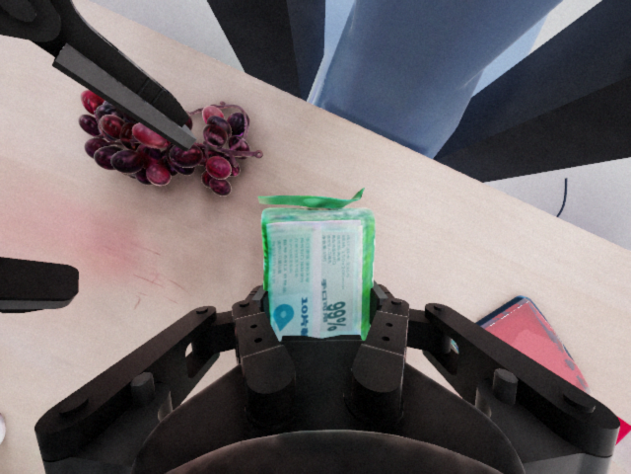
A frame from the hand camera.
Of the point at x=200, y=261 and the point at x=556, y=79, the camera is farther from the point at x=556, y=79.
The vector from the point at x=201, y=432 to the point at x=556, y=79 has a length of 477 mm.
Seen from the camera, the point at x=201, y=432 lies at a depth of 46 mm.
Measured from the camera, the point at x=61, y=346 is 214 mm away.
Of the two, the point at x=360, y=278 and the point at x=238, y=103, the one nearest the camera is the point at x=360, y=278.
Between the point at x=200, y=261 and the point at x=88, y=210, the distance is 115 mm.
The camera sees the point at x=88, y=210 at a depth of 195 mm.
